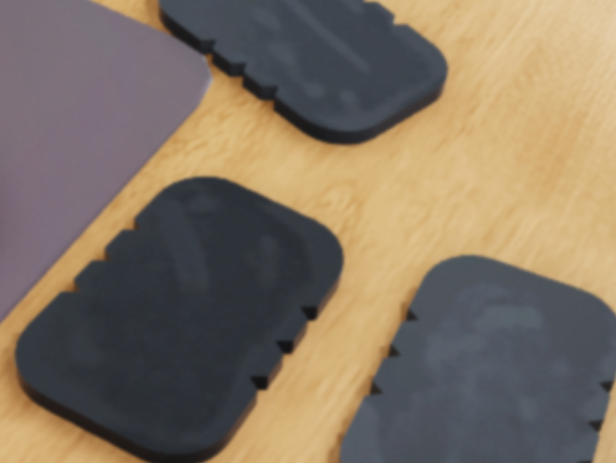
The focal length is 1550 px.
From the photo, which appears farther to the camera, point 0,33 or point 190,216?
point 0,33

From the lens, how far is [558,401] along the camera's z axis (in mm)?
345

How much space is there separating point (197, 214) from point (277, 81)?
0.054 meters

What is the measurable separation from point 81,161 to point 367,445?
10.8 centimetres

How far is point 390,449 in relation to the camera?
33.1cm

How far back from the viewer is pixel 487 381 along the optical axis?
34.7 cm

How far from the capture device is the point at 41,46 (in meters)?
0.414

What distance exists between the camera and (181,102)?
1.327ft

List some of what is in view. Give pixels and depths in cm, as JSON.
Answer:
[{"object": "black plate", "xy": [361, 70], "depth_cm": 41.7}]

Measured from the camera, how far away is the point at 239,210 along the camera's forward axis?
1.234 ft

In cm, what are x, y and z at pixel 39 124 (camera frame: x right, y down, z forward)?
(-6.8, -2.7, 39.3)

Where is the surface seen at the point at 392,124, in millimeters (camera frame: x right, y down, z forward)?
(22, -28, 409)

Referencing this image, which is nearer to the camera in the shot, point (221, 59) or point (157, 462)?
point (157, 462)

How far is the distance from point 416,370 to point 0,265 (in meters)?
0.099

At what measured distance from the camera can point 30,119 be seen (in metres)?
0.394

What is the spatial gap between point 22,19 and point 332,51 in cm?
8.4

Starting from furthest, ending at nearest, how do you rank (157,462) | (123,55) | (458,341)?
(123,55) > (458,341) > (157,462)

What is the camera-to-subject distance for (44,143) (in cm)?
38.9
